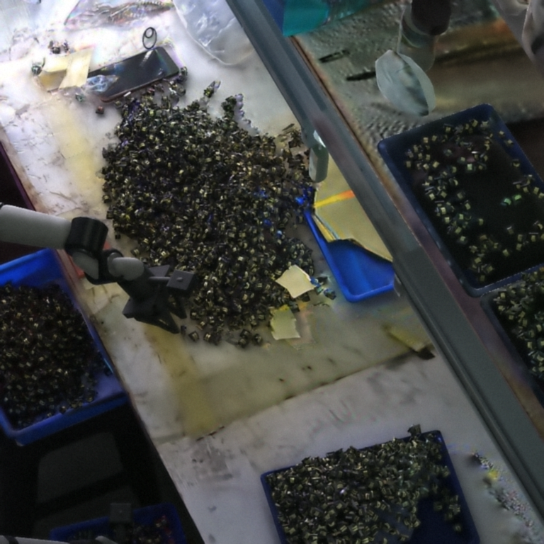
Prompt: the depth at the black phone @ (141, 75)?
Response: 4.08 meters

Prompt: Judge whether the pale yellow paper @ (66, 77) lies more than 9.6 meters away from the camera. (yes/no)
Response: No

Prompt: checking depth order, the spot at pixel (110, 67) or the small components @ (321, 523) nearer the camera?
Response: The small components @ (321, 523)

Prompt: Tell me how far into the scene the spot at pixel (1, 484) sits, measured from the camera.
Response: 4.02 meters

